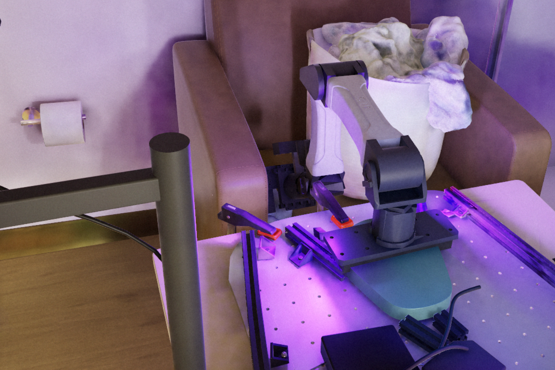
What depth does the camera see the crumpled towel seen at [447, 82] at (meters)? Leave out the unit.
1.5
Planning a pinch grasp: is the toilet paper roll seen at [55, 124] narrower than the 0.05 metres finger gap? (yes/no)
no
What's the depth to the toilet paper roll seen at [55, 124] (meters)? Leave out the unit.
1.8
